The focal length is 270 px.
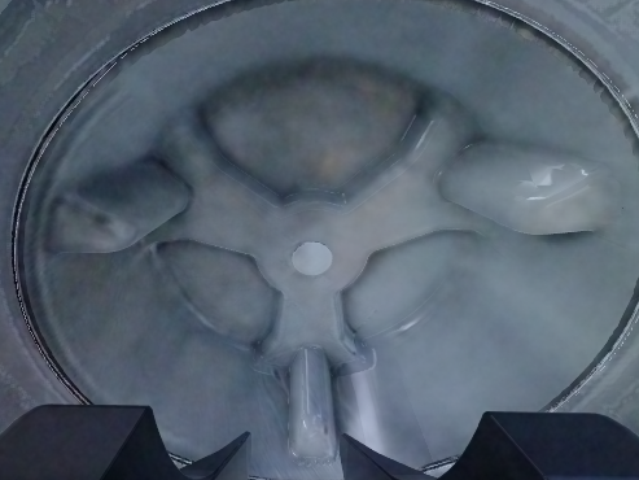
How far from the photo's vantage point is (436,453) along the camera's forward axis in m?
0.171

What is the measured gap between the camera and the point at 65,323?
105 mm

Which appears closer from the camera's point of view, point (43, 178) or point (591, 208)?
point (43, 178)

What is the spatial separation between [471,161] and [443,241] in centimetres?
7.0

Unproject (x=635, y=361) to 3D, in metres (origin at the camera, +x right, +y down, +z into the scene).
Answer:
(0.118, 0.045, 0.124)

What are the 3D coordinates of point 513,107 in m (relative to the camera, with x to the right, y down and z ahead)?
(0.070, -0.050, 0.108)

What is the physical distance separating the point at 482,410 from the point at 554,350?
0.168 feet

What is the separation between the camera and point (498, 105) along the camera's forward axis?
0.115 m

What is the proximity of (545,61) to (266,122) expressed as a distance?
11.5cm

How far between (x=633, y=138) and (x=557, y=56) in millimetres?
34

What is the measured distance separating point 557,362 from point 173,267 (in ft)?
0.738

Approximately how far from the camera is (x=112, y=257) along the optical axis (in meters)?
0.131

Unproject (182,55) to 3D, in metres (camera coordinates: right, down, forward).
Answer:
(-0.040, -0.053, 0.068)

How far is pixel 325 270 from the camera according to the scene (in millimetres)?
180

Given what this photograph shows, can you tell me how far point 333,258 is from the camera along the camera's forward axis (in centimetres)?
17.8

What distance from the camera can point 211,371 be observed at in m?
0.191

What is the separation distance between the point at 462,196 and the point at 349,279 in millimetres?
83

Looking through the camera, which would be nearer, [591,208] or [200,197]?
[591,208]

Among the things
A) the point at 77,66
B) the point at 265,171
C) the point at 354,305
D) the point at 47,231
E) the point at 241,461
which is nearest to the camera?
the point at 77,66

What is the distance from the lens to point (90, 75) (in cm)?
5.5

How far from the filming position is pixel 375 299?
220 mm

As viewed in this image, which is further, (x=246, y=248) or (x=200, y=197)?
(x=246, y=248)

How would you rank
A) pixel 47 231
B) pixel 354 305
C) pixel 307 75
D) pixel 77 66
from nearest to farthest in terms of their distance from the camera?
1. pixel 77 66
2. pixel 47 231
3. pixel 307 75
4. pixel 354 305
